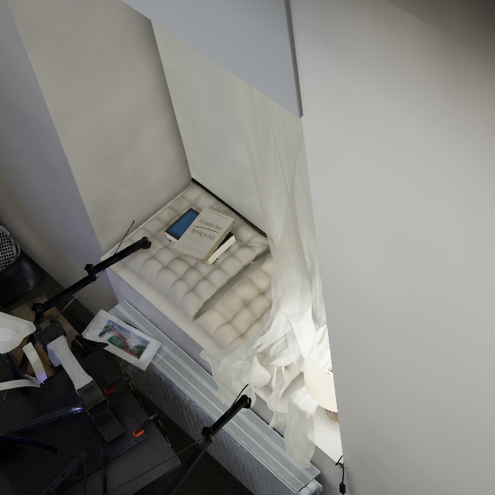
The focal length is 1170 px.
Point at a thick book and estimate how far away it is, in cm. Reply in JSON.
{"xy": [200, 245], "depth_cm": 418.6}
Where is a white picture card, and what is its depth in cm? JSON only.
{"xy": [130, 338], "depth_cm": 437.9}
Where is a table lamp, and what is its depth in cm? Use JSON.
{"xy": [324, 386], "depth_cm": 359.0}
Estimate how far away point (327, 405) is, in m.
3.65
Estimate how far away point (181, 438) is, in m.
4.72
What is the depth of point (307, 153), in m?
2.56
